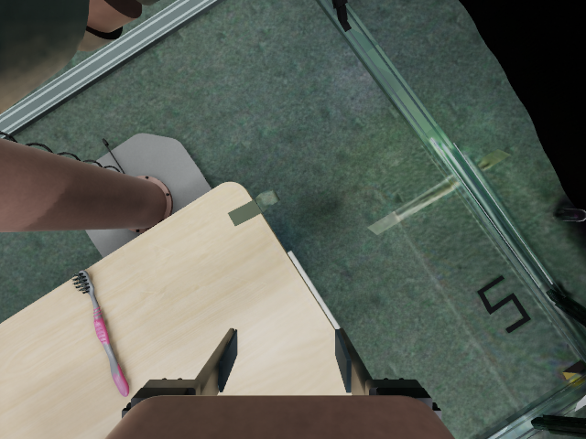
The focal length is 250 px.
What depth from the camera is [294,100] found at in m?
0.938

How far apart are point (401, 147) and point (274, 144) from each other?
482 millimetres

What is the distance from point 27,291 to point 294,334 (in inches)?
46.97

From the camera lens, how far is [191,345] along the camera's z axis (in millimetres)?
340

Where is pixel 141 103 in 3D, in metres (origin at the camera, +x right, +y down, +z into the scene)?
(-0.585, -0.447, 0.948)

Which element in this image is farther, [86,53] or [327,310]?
[86,53]

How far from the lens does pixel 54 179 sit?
1.586ft

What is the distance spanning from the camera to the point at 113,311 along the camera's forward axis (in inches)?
13.51

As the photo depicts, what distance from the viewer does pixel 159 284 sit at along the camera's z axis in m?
0.343

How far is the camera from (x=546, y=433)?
90.2cm

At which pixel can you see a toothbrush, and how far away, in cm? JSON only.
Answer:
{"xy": [98, 320], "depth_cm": 33.2}

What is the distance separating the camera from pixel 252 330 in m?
0.339

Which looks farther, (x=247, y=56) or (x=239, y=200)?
(x=247, y=56)

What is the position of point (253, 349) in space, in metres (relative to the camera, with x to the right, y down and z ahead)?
(-0.055, 0.180, 0.339)

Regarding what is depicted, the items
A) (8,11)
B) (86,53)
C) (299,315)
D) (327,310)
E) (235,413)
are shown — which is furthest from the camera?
(86,53)

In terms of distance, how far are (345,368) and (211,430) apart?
0.094 meters

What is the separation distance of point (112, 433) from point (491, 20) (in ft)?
4.411

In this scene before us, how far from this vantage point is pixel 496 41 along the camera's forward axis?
0.890 m
